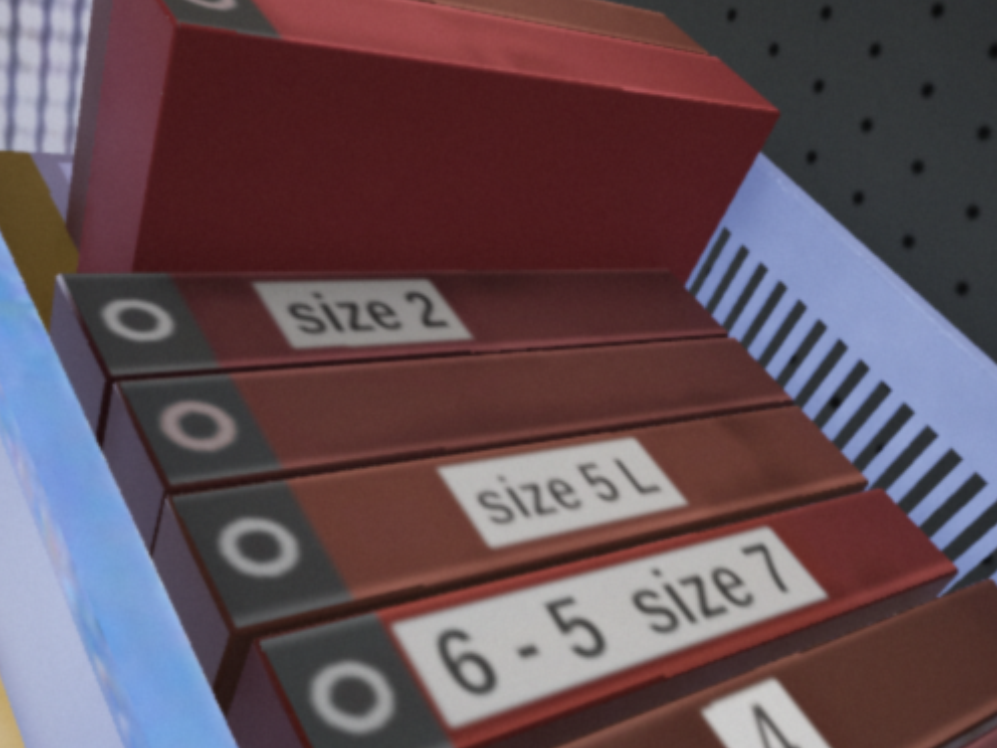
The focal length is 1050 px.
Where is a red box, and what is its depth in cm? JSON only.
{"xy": [608, 127], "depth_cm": 26.4}
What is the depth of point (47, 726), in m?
0.185
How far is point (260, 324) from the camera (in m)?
0.221
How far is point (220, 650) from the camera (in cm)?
16.8
